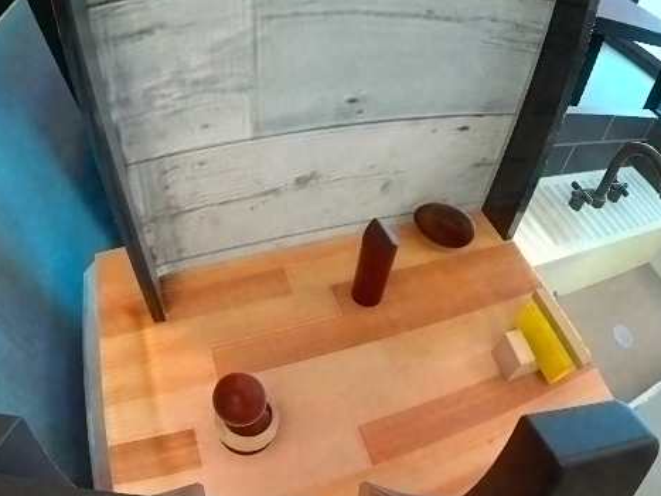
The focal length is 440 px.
Q: From where the camera stands, is the spot at 617,196 or the yellow block at 558,369 closer?
A: It's the yellow block at 558,369.
Q: From where the camera stands, is the small beige wooden block at 511,366 or the dark red pawn at 248,397 closer?
A: It's the dark red pawn.
Q: From where the camera stands, is the dark brown egg at 457,233 or the spot at 320,452 closer?
A: It's the spot at 320,452.
Q: From where the camera stands, is the cream wooden ring at 261,441 or the dark red cylinder at 365,288 closer?
A: It's the cream wooden ring.
Q: From where the camera stands, is the wooden bar at 554,320 or the spot at 351,258 closer?
A: It's the wooden bar at 554,320.
Q: From where the camera stands, is the spot at 99,71 or the spot at 333,245 closer?
A: It's the spot at 99,71.
